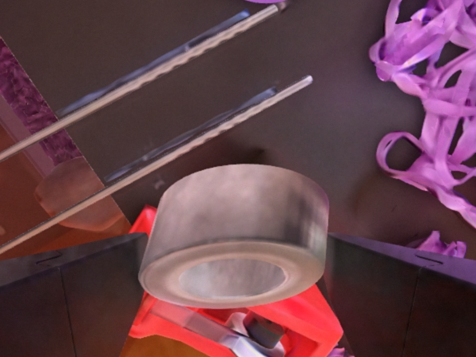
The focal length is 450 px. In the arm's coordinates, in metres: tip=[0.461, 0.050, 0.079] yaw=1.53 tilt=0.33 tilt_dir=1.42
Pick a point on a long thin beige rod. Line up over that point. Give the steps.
Long thin beige rod: pixel (119, 183)
Where the gripper would land: (146, 114)
Gap right in the picture ~ -0.020 m
Gap up in the picture ~ -0.040 m
Picture right, in the arm's axes = (cos(yaw), sin(yaw)) = (cos(1.53), sin(1.53)) = (0.041, 0.999)
Picture up, in the arm's axes = (-sin(yaw), cos(yaw)) = (-0.999, 0.041)
Move = gap right * picture right + gap up * picture up = -0.020 * (0.041, 0.999) + (-0.040) * (-0.999, 0.041) = (0.039, -0.022) m
Target = tip + move = (0.461, 0.050) + (0.039, -0.022) = (0.500, 0.028) m
Length of the move = sqrt(0.039**2 + (-0.022)**2) = 0.045 m
Lined up before the move (within 0.02 m)? 0.045 >= 0.02, so no
